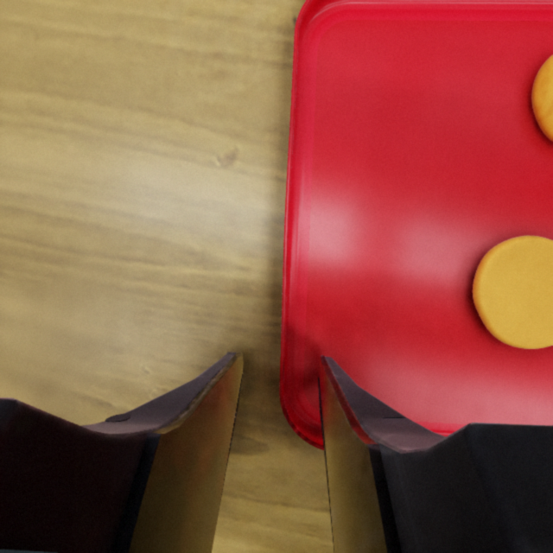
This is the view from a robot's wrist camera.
**What's the camera's distance to the point at (318, 413) in inches? Use a full sentence.**
The range from the camera to the point at (318, 413) is 6.0 inches.

**Could you estimate how far the point at (401, 145) is from the camera in inches? Use a full sentence.**
The distance from the camera to the point at (401, 145) comes out to 5.8 inches.

**depth of the point at (522, 232)
Measure in inches. Tell me briefly.**
The point at (522, 232) is at a depth of 5.8 inches.

**how far away is the point at (289, 511) from the point at (401, 145)
Measure in inches. Use a full sentence.**
The distance from the point at (401, 145) to the point at (289, 511) is 6.4 inches.

**Distance of the point at (310, 378) relative to the point at (318, 413) in inches? Use a full sentence.**
The distance from the point at (318, 413) to the point at (310, 378) is 0.6 inches.

**Please report the distance between the lens and the point at (550, 377). Measure in inches. Use a full sentence.**
The point at (550, 377) has a depth from the camera of 5.8 inches.

